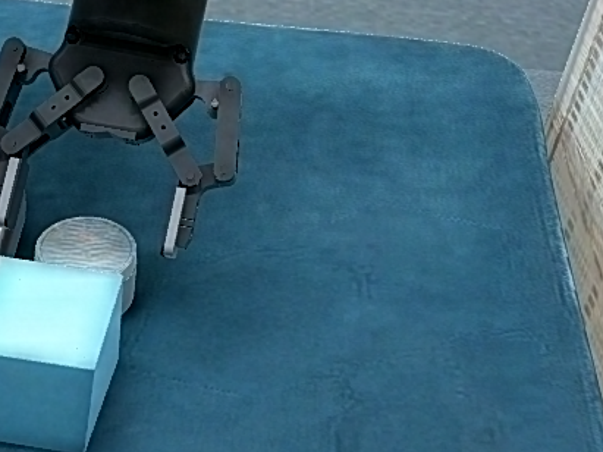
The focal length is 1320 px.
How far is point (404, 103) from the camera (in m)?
1.044
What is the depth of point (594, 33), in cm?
103.3
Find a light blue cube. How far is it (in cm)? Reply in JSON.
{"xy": [28, 358], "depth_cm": 67.6}
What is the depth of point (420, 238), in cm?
90.7
